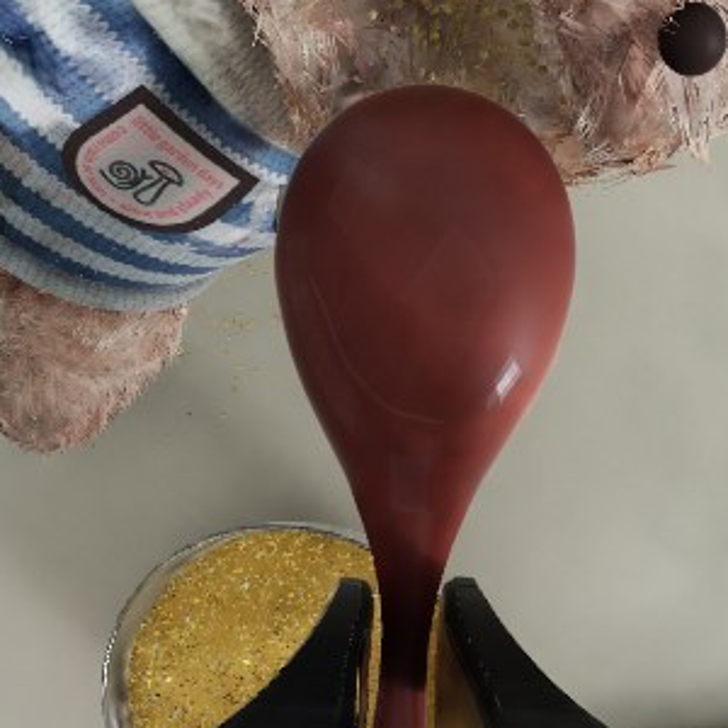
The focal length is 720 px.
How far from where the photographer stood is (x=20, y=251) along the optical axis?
15.4 centimetres

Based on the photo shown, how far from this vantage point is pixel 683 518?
0.27 m

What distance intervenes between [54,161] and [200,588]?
0.17 metres

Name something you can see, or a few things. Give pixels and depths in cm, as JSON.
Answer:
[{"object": "dark red spoon", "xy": [408, 377], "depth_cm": 9.0}, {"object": "teddy bear", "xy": [20, 76], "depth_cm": 11.1}]

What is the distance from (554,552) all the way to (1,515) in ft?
0.85

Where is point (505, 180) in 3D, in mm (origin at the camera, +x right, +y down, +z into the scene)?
(18, -23, 88)

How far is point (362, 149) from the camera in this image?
0.300 ft

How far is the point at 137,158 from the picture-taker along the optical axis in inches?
5.17

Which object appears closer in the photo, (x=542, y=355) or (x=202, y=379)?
(x=542, y=355)

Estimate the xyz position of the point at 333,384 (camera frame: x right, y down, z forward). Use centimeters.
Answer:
(-0.4, 0.3, 9.4)

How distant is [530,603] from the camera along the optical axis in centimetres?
27.3

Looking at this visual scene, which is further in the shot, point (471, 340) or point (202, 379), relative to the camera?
point (202, 379)

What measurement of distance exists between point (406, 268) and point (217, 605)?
0.19 metres

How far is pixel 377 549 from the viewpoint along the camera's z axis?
0.11 meters

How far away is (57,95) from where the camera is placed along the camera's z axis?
11.6 cm

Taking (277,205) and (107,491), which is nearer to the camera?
(277,205)

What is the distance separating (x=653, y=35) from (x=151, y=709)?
10.31 inches

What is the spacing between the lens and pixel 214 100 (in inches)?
4.97
